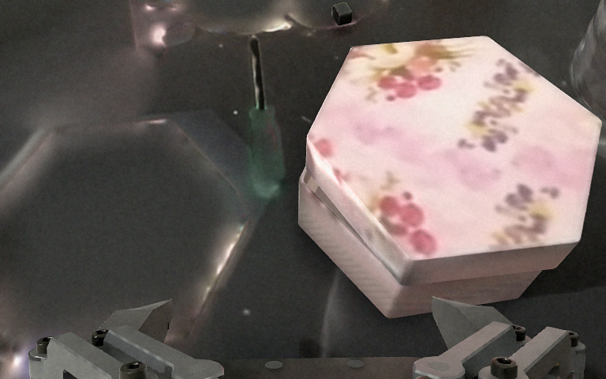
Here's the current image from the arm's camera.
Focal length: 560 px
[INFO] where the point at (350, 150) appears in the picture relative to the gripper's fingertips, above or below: Above.
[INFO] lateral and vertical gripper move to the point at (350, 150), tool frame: Right 26mm / up 57mm.
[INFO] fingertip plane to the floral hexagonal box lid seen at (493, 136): 52mm.
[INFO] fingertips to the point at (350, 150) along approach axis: 48mm.
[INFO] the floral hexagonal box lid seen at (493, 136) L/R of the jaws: Right.
